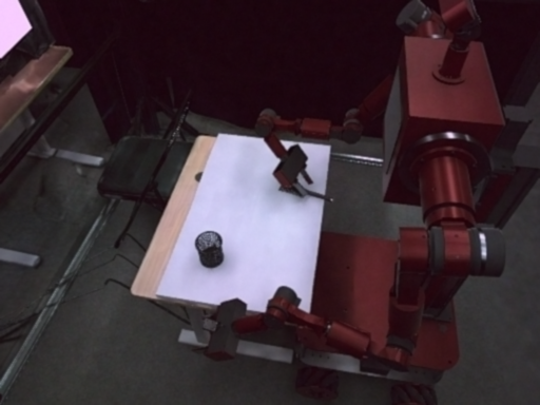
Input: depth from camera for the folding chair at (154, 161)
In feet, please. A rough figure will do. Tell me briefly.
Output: 7ft from the camera.
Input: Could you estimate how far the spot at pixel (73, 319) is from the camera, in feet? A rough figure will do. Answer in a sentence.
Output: That's 7ft.
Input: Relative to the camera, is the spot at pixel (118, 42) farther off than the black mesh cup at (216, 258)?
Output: yes
